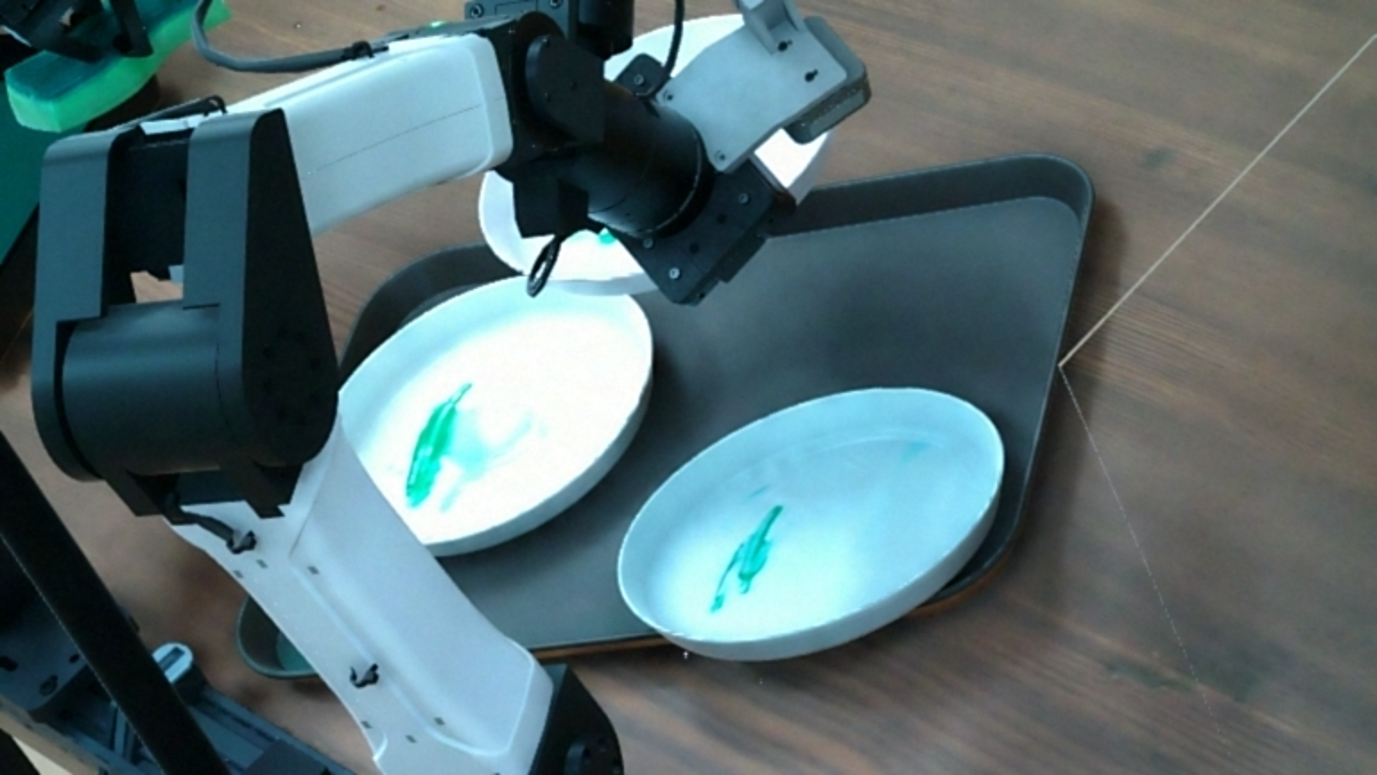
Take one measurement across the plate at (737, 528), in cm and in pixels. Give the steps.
Actual span ≈ 18.4 cm
Edge pixels: (630, 608), (1002, 442)
Apparent span = √((1002 - 630)² + (608 - 442)²) = 407 px
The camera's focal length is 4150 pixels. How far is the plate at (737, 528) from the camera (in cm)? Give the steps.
Distance = focal length · actual span / apparent span = 4150 · 18.4 / 407 = 187.6 cm
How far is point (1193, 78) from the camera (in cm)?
204.9
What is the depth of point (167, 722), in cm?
179.8
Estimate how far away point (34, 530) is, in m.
1.73
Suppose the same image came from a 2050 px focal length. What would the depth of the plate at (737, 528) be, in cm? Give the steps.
Distance = focal length · actual span / apparent span = 2050 · 18.4 / 407 = 92.7 cm
